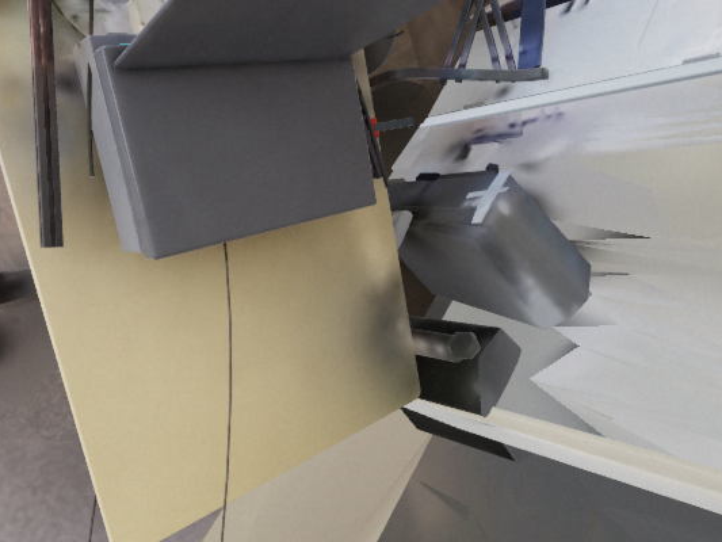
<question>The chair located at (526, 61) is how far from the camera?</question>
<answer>1457 mm</answer>
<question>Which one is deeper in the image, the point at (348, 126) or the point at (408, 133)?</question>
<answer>The point at (408, 133)</answer>
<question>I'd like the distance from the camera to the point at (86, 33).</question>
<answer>890 mm</answer>
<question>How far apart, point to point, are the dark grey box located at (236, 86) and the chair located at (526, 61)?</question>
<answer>830 mm</answer>
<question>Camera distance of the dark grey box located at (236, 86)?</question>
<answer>909 mm</answer>
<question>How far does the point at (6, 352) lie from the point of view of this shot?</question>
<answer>1527 mm</answer>
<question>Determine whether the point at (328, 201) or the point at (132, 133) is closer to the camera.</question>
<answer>The point at (132, 133)</answer>
